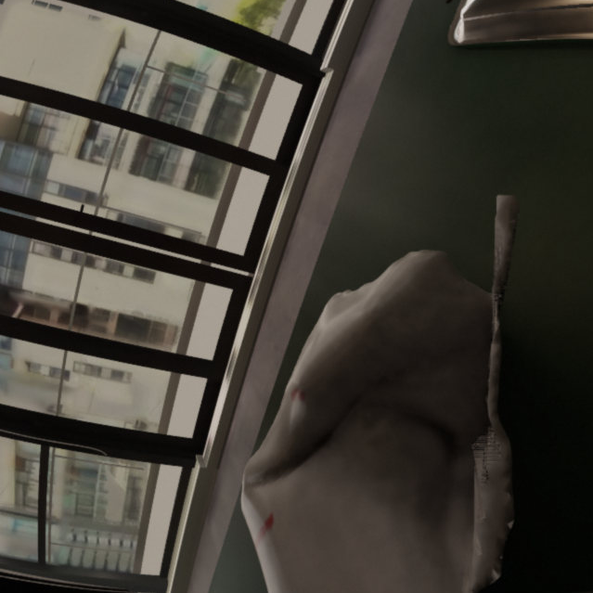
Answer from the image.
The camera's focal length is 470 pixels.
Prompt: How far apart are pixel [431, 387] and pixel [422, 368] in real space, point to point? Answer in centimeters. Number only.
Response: 0.8

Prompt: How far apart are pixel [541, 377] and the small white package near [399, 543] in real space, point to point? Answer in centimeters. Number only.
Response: 10.4

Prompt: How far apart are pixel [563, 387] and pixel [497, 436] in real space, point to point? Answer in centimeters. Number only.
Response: 13.3

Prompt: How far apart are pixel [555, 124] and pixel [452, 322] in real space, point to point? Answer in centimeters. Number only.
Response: 12.2

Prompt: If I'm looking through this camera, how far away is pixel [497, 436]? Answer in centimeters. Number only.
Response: 5.8

